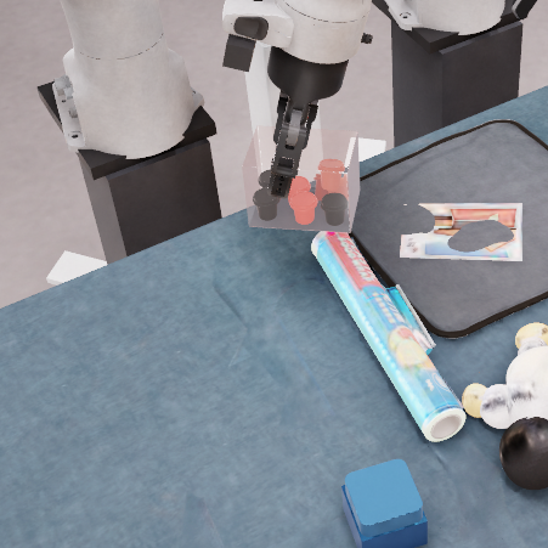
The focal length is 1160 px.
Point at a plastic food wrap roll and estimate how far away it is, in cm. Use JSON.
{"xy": [441, 405], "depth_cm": 112.6}
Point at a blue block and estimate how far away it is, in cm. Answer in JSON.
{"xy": [396, 508], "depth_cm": 102.9}
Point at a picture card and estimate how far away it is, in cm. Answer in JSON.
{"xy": [510, 216], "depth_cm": 137.4}
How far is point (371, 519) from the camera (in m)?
1.02
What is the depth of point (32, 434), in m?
1.17
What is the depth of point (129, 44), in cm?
136.7
